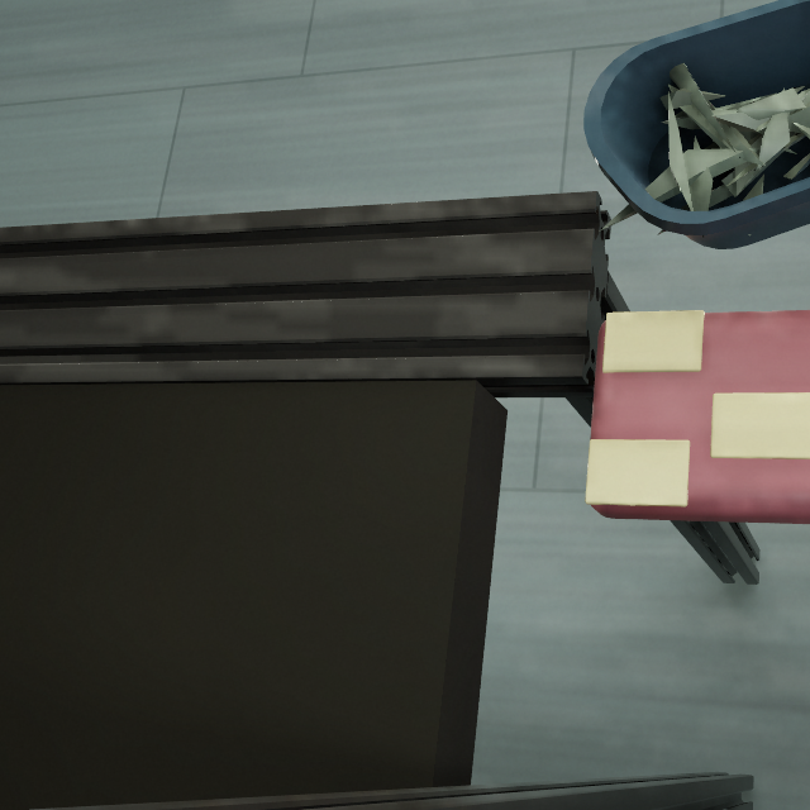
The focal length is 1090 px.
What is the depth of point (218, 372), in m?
0.52
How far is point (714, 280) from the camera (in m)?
1.29
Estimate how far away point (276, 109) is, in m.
1.55
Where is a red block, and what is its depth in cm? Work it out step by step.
Pixel: (743, 451)
Opposite edges: (729, 311), (729, 521)
Apparent size = 521 - 311 = 210 px
Real size ≈ 8.4 cm
Depth = focal length × real size / apparent size = 1090 × 8.4 / 210 = 43.6 cm
